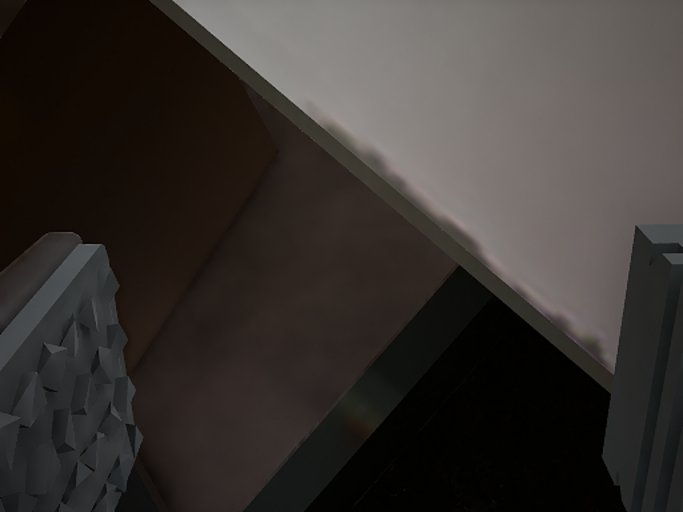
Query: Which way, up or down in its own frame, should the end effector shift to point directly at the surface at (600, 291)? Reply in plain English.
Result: To aim directly at the surface at (600, 291), the end effector must shift, in its own frame, down.
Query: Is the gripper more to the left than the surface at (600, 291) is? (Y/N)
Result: Y
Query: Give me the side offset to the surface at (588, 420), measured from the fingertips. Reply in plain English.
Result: 127mm to the right to line up with the surface at (588, 420).
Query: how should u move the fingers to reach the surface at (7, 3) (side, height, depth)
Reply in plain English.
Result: It needs 146mm to the left, 5mm up and 264mm forward.
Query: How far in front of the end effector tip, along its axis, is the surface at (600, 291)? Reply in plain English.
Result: 37mm ahead.
